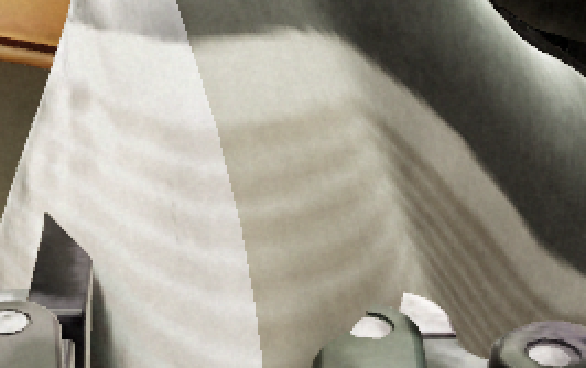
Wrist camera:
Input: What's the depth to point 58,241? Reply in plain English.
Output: Its depth is about 15.2 centimetres.
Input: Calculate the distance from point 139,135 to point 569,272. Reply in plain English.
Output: Estimated: 13.2 centimetres.
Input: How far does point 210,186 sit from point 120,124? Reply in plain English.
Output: approx 1.8 centimetres
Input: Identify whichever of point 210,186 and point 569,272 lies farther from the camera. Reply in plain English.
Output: Point 569,272 is further away.
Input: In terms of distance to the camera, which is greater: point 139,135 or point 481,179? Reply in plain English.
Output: Point 481,179 lies farther out.
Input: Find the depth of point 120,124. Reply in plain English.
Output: 13.7 centimetres.
